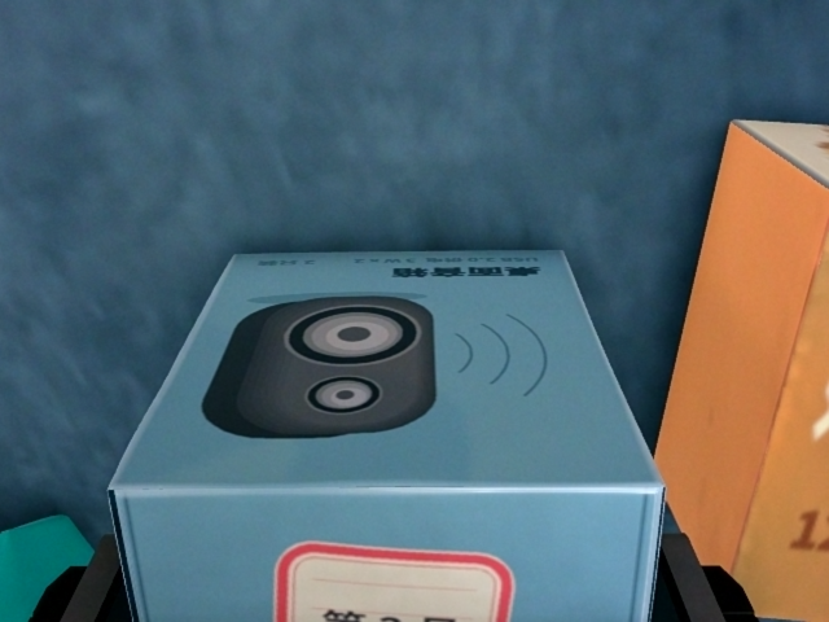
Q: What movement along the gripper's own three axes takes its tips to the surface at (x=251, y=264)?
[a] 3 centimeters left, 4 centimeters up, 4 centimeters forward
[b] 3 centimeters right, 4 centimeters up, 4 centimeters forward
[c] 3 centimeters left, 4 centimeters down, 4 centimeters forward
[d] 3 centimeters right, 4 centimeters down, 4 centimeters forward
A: [a]
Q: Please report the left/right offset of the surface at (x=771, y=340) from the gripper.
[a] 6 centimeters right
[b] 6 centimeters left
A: [a]
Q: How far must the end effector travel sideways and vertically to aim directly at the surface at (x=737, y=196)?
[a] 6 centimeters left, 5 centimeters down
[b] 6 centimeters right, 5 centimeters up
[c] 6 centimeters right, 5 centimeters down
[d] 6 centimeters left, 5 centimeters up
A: [b]
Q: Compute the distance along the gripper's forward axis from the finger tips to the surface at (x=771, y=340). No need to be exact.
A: 1 centimeter
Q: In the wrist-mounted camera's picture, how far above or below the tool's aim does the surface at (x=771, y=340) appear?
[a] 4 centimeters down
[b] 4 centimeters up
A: [b]
